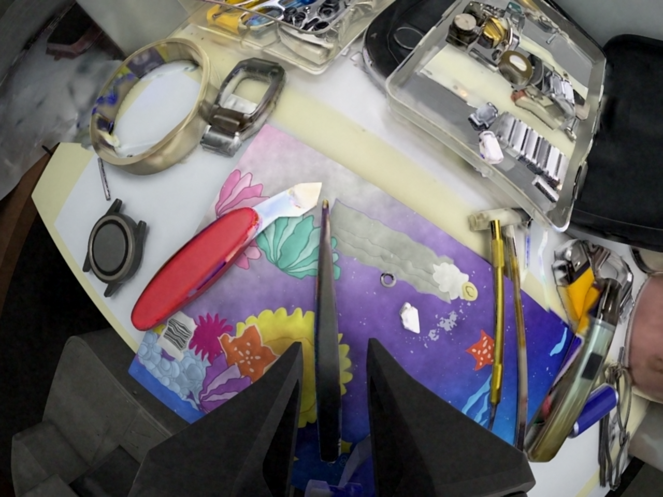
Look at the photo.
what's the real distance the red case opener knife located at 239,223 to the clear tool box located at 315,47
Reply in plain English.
Around 3.6 inches.
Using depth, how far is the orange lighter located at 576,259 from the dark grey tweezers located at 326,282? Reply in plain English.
About 5.4 inches.
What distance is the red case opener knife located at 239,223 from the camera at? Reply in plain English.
Around 4.8 inches.
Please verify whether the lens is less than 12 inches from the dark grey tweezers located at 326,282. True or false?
true
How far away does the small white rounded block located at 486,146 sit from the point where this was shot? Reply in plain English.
Roughly 4.7 inches from the viewpoint.
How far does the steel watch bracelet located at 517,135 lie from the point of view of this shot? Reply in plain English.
Somewhere near 4.8 inches.
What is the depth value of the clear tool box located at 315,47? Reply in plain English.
It's about 4.7 inches away.
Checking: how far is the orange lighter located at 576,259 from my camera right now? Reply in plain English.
I'd estimate 4.9 inches.
